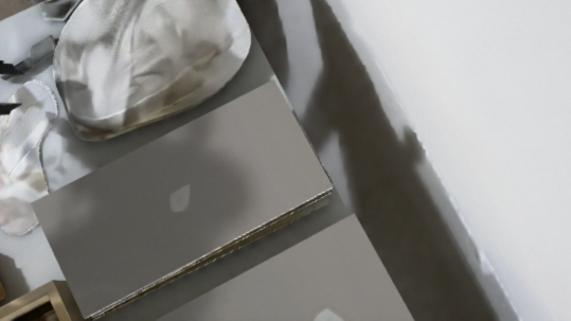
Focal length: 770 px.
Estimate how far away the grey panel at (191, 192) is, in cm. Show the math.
Real span ≈ 32.3 cm
Edges: (57, 261), (304, 135)
Apparent span = √((304 − 57)² + (261 − 135)²) = 277 px
Distance = focal length × real span / apparent span = 770 × 32.3 / 277 = 89.8 cm
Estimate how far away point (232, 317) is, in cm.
87.4
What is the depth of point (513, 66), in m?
0.701
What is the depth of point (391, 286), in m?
0.882
